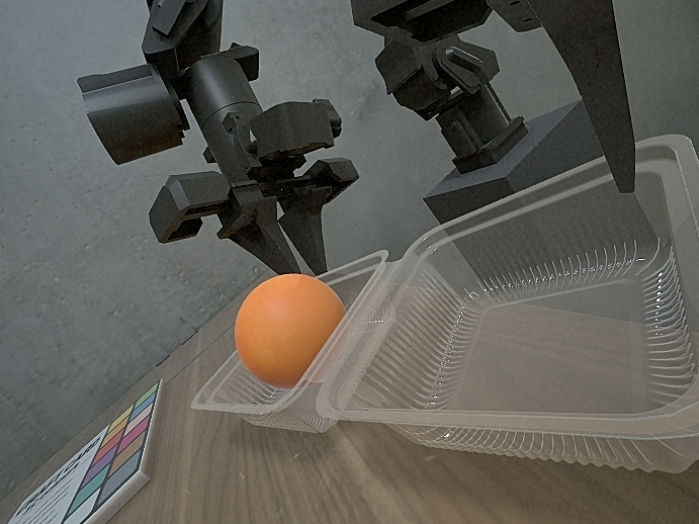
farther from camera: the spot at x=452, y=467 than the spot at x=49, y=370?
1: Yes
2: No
2
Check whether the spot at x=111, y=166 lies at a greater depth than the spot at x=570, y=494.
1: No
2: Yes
2
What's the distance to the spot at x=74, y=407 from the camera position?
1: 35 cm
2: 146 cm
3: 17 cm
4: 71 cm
4
